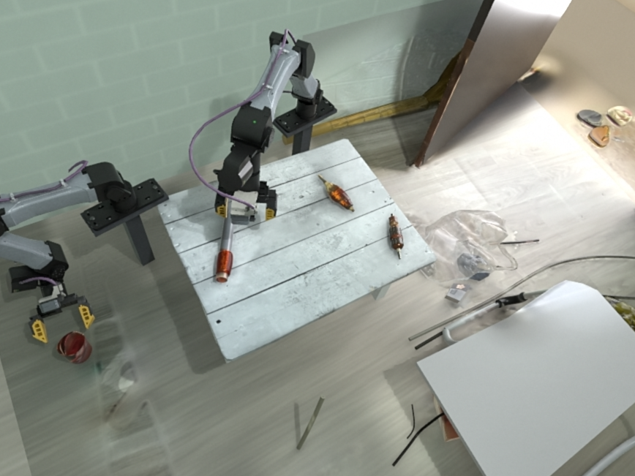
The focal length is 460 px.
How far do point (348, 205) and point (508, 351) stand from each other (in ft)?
1.872

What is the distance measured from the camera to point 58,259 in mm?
1201

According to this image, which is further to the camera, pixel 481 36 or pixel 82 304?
pixel 481 36

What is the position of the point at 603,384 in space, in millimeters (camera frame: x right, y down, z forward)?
(731, 375, 1198)

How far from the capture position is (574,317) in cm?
129.5

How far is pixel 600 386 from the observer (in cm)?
119.5

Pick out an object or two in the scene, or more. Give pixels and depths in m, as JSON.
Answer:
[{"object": "dark red open cylinder", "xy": [69, 348], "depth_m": 1.278}, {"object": "long yellow-brown bar", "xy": [436, 92], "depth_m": 2.023}, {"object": "clear plastic bag", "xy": [459, 252], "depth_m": 1.539}, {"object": "white folding furniture", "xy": [543, 352], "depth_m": 1.230}]

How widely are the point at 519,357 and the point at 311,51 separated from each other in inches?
36.60

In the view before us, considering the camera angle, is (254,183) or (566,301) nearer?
(254,183)

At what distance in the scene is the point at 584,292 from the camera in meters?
1.344

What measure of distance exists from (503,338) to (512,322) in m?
0.061

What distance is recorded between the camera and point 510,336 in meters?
1.244

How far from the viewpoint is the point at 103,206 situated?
1.207 meters

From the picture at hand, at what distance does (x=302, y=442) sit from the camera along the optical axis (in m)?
1.210

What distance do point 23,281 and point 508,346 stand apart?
1.285m

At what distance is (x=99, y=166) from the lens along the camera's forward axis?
1.104m

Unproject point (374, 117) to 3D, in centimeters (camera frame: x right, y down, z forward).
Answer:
(23.9, -50.9, 194.9)

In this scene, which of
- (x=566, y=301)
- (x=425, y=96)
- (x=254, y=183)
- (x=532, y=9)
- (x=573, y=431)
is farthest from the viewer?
(x=425, y=96)
